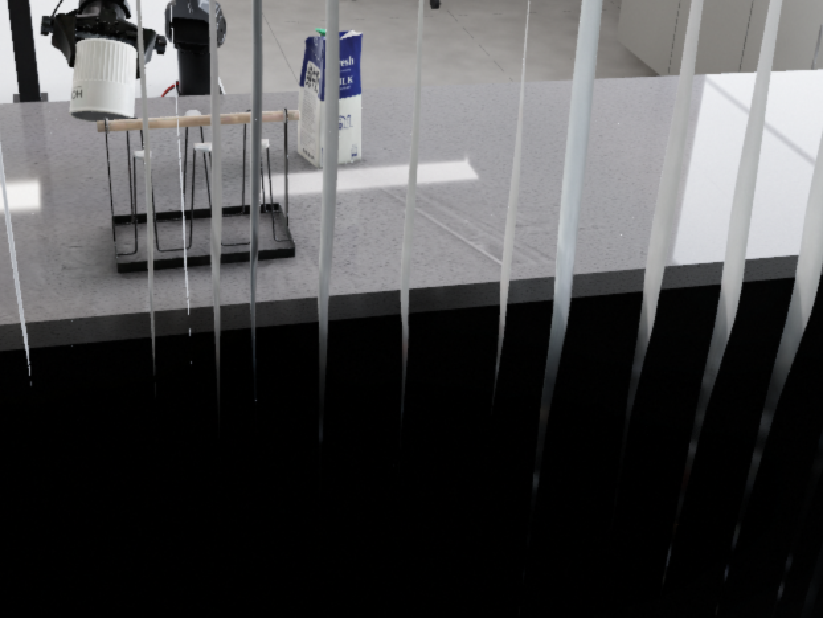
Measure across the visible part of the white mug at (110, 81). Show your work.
Real span: about 7.7 cm
Opposite edges: (72, 78), (134, 84)
Span in pixels = sqrt((134 - 72)^2 + (84 - 78)^2) = 62 px
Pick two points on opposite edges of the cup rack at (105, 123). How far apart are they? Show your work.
Real span: about 18.7 cm
Opposite edges: (119, 120), (126, 272)
Span in pixels = sqrt((126 - 119)^2 + (272 - 120)^2) = 152 px
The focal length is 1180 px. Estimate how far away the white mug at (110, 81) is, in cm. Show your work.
Distance from the camera = focal length * real span / span in pixels = 1180 * 7.7 / 62 = 146.5 cm
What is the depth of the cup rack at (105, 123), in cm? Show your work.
Distance from the camera = focal length * real span / span in pixels = 1180 * 18.7 / 152 = 145.2 cm
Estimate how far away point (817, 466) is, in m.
1.80
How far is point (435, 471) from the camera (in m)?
1.70
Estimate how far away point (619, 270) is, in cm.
154.6
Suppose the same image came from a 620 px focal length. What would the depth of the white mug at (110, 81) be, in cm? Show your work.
Distance from the camera = focal length * real span / span in pixels = 620 * 7.7 / 62 = 77.0 cm
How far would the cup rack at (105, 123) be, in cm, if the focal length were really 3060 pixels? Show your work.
Distance from the camera = focal length * real span / span in pixels = 3060 * 18.7 / 152 = 376.5 cm
